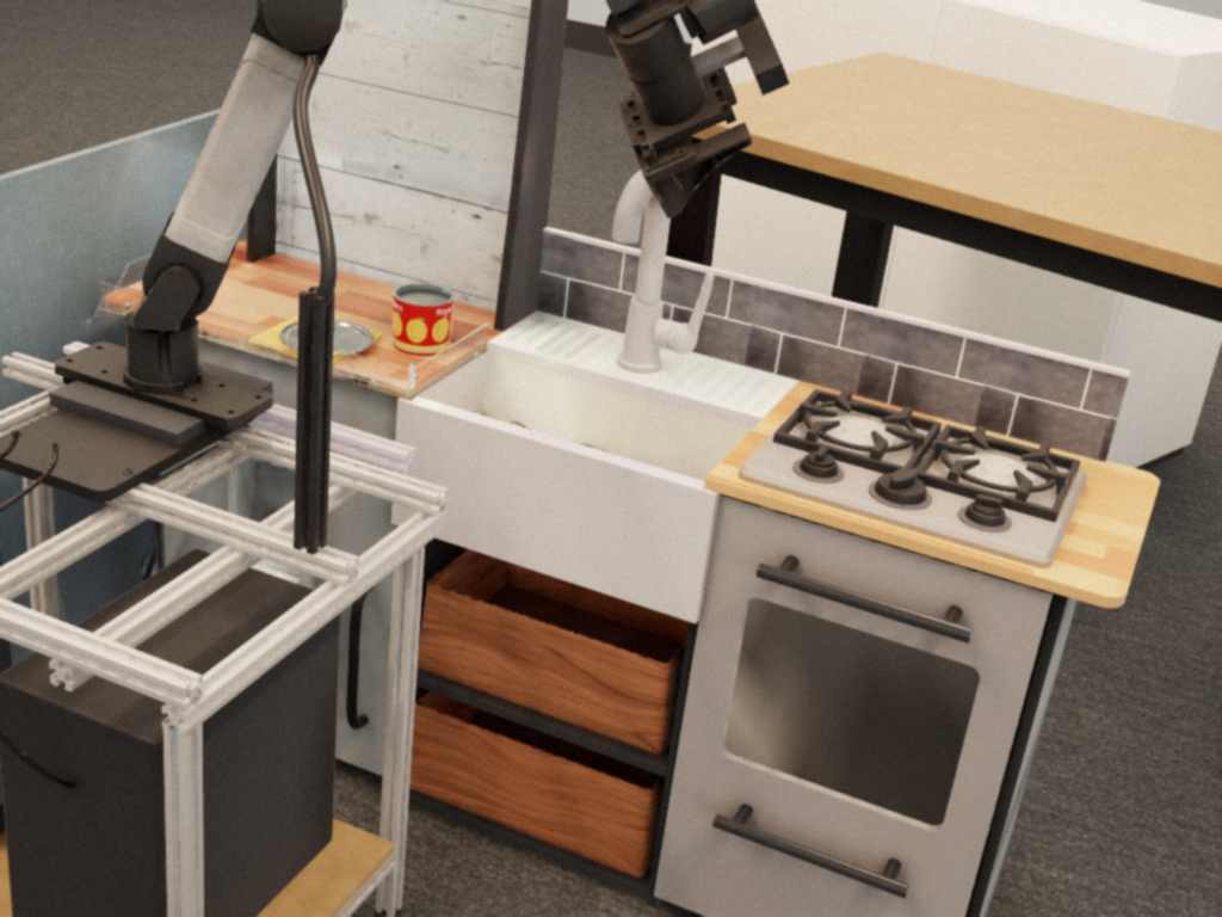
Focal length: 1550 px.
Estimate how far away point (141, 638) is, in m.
1.167
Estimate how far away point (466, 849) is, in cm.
172.3
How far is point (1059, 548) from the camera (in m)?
1.384
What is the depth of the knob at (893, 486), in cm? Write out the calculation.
Physical size ≈ 4.6 cm
Opposite edges: (875, 486), (925, 486)
Size in the image = 925 − 875 = 50 px
Depth = focal length × physical size ÷ size in the image = 1550 × 4.6 ÷ 50 = 142.6 cm
